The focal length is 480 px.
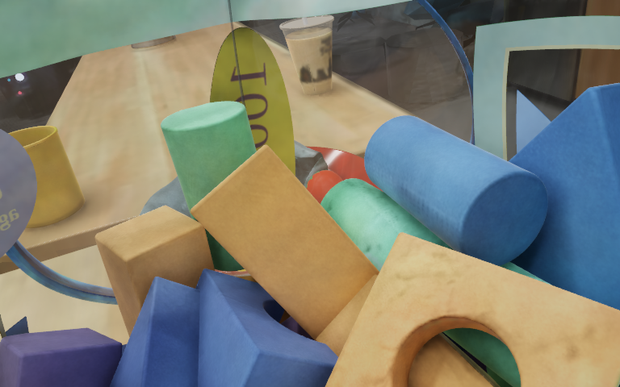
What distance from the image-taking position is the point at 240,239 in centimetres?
17.4

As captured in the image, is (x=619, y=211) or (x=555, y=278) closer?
(x=619, y=211)

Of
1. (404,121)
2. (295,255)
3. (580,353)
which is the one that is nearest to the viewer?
(580,353)

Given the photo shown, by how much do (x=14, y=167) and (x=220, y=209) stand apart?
8.4 centimetres

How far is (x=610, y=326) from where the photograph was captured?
0.417 ft

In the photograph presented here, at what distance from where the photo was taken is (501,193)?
16.2 cm

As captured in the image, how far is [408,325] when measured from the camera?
0.500 ft

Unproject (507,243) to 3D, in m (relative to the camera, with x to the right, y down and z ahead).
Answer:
(0.072, 0.018, 0.173)

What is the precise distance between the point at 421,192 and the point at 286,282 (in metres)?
0.06

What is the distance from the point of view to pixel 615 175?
15.8 cm

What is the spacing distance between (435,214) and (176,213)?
12.2 cm

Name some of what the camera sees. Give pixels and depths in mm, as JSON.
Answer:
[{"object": "orange block", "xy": [277, 202], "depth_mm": 174}, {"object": "blue cylinder", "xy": [496, 220], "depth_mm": 166}]

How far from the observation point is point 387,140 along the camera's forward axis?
0.21 metres

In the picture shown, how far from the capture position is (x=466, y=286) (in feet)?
0.49

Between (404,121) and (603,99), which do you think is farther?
(404,121)

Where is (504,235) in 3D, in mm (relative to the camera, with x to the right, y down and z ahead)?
(70, 15, 171)

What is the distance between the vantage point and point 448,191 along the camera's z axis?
0.17m

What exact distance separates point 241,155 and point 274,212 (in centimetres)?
4.6
